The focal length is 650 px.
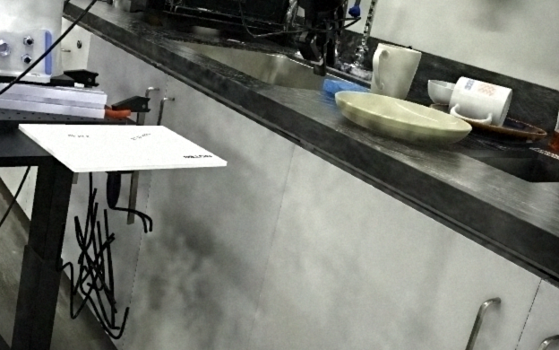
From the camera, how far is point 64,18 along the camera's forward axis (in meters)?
1.934

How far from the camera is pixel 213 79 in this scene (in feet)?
4.068

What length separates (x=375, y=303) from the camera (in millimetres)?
906

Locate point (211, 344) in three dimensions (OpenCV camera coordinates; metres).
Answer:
(-0.131, 0.328, 1.259)

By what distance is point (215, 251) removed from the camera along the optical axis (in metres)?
1.248

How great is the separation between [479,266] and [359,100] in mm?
456

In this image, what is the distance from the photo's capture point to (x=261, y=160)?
44.40 inches

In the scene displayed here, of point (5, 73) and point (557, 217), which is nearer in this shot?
point (557, 217)

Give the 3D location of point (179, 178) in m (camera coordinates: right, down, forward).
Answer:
(-0.210, 0.007, 1.362)

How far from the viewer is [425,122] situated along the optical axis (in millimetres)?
1142

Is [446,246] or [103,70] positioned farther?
[103,70]

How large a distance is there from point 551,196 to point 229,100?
23.13 inches

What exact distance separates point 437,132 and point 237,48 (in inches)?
36.59

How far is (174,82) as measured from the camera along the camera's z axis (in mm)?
1381

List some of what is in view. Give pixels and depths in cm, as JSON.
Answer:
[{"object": "black dish rack", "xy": [175, 18], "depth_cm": 176.7}, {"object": "cream mug", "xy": [390, 67], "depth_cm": 134.9}, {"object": "pale yellow-green plate", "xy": [401, 115], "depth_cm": 115.9}]

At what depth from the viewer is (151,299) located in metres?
1.467

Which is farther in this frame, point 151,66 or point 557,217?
point 151,66

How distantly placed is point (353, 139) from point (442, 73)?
708 mm
